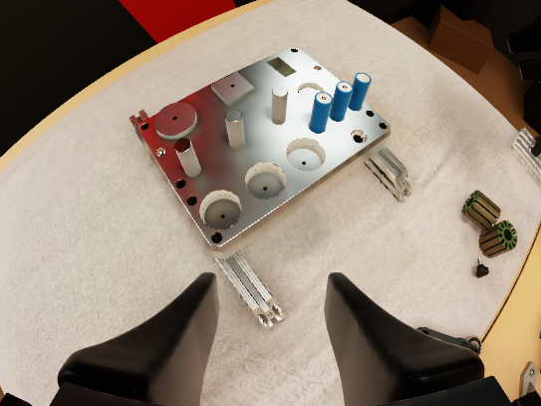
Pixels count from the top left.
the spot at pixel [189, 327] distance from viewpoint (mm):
76
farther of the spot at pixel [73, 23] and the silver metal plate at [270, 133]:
spot at pixel [73, 23]
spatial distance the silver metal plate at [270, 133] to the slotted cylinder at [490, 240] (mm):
309
